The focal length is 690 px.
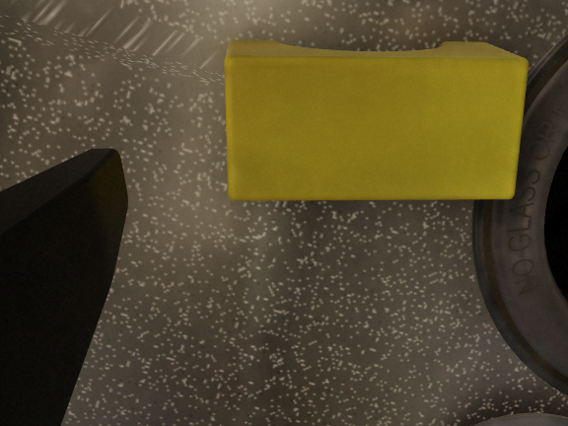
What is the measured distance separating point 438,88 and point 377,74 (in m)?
0.013

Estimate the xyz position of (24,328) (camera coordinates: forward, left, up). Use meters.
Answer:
(0.082, 0.030, -0.013)

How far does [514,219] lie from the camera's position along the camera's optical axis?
17.5 cm

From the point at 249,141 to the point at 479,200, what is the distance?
0.222 ft

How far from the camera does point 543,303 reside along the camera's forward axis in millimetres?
182

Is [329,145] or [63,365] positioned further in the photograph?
[329,145]

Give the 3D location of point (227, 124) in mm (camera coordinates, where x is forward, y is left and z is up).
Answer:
(138, 11, 17)

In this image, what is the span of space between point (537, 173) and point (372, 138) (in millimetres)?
56

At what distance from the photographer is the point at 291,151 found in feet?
0.455

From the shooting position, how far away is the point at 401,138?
138 mm

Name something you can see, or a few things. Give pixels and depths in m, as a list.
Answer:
- yellow block (283, 105): 0.136 m

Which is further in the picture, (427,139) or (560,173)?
(560,173)

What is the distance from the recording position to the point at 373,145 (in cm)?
13.9

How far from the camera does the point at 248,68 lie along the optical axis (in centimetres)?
13.3

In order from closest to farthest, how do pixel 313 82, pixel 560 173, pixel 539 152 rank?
1. pixel 313 82
2. pixel 539 152
3. pixel 560 173

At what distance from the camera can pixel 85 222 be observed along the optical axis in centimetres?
9.5

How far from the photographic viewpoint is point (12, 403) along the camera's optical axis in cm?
8.0
